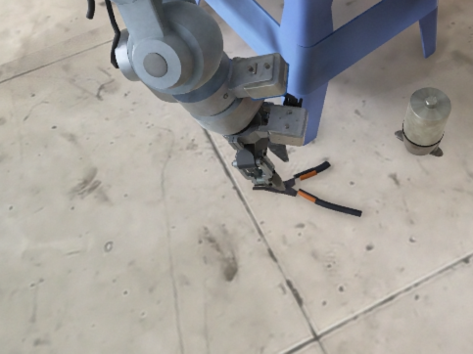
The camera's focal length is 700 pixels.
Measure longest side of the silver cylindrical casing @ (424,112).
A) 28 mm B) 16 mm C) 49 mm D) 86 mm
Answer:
D) 86 mm
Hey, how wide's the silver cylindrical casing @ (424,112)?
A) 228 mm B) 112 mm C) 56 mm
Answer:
C) 56 mm
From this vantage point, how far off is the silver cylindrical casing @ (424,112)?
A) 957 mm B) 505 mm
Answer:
A) 957 mm
